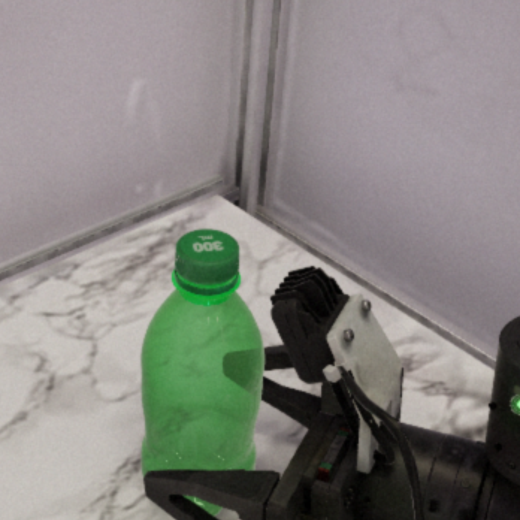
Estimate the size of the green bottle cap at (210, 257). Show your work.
Actual span ≈ 3.0 cm
Opposite edges: (174, 257), (239, 257)
Span in the image = 239 - 174 = 65 px
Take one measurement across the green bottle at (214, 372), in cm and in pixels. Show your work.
Actual span ≈ 6.0 cm
Opposite edges: (141, 372), (264, 372)
Span in the image = 264 - 141 = 123 px
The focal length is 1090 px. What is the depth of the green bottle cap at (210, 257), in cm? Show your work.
Depth = focal length * actual span / span in the image = 1090 * 3.0 / 65 = 50.3 cm
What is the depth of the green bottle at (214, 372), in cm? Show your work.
Depth = focal length * actual span / span in the image = 1090 * 6.0 / 123 = 53.2 cm
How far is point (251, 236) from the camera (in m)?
0.81
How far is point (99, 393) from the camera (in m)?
0.67
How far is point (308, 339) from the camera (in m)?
0.49
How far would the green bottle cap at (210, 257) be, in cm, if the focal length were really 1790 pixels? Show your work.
Depth = focal length * actual span / span in the image = 1790 * 3.0 / 65 = 82.6 cm
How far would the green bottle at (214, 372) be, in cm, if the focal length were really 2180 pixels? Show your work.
Depth = focal length * actual span / span in the image = 2180 * 6.0 / 123 = 106.3 cm
